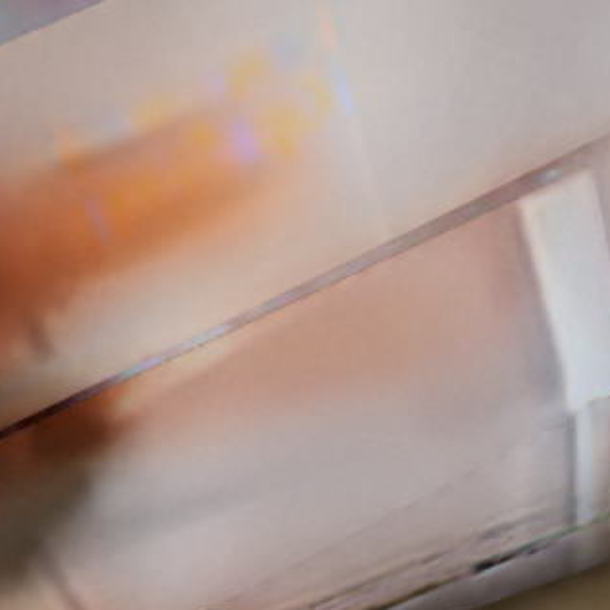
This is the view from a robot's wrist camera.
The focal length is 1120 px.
Estimate the distance from the camera to the point at (x=224, y=355). (in inches) 6.4
Can you estimate how far the point at (x=112, y=87) is from the point at (x=301, y=441), in inches? 2.5
Distance of the point at (x=224, y=355) relative to the point at (x=491, y=553), in inches? 2.8
How much distance separates the camera from the point at (x=137, y=49), in inches? 5.4
Say how far the point at (x=137, y=49) is from the point at (x=553, y=356). (in inches) 3.5
The point at (x=553, y=356) nearer to the lens than the point at (x=112, y=87)? Answer yes or no. No
distance camera the point at (x=491, y=553)
(in inches) 7.9
